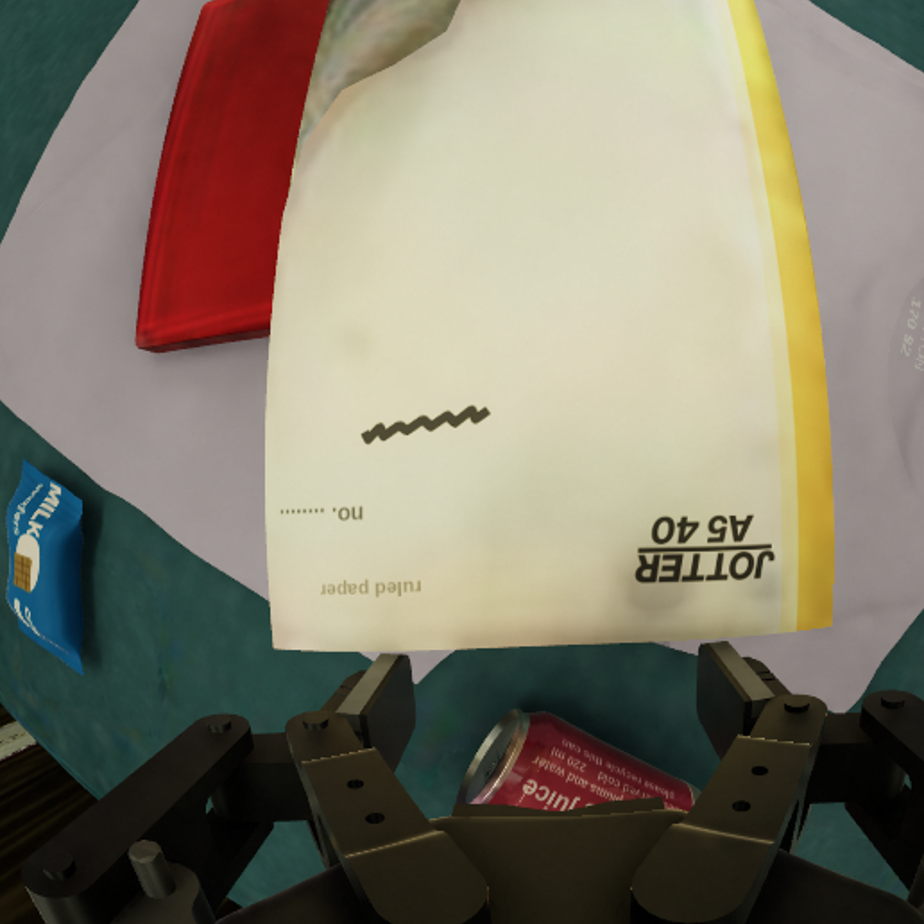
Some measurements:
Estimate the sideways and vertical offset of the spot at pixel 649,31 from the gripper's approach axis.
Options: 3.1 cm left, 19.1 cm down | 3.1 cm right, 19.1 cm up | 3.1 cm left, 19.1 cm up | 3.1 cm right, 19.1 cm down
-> 3.1 cm right, 19.1 cm up
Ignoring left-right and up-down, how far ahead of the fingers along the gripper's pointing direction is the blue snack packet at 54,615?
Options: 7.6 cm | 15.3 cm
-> 7.6 cm
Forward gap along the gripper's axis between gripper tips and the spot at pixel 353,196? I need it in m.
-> 0.007 m
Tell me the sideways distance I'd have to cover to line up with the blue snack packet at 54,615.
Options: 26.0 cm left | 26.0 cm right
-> 26.0 cm left
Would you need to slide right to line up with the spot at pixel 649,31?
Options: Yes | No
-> Yes
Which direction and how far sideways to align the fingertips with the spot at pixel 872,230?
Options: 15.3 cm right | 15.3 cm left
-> 15.3 cm right
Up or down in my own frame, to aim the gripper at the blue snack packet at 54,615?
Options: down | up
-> down
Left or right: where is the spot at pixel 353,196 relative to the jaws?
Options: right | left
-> left
